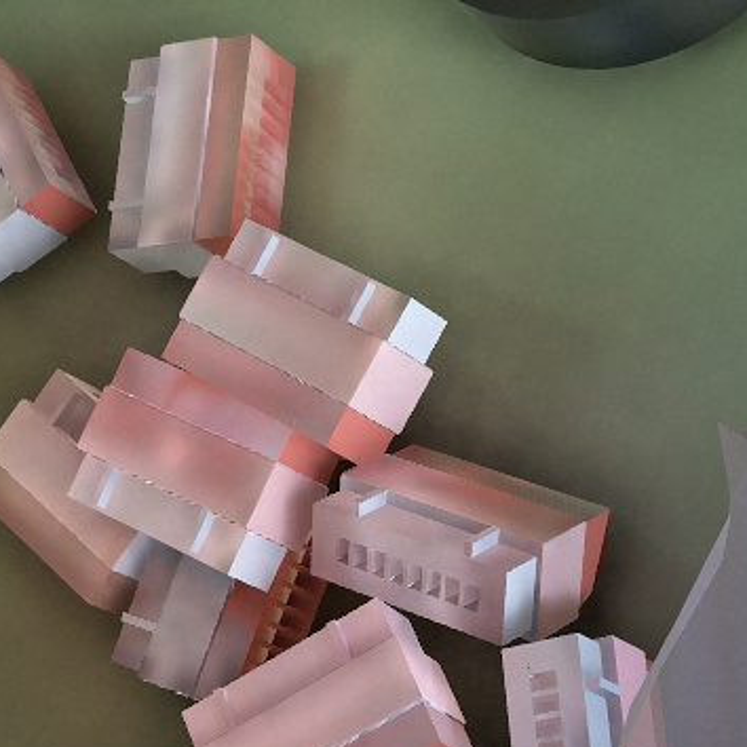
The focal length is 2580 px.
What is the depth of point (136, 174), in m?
0.370
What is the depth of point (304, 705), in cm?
31.5
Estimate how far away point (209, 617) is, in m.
0.341
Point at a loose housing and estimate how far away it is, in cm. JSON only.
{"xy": [178, 180], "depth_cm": 36.3}
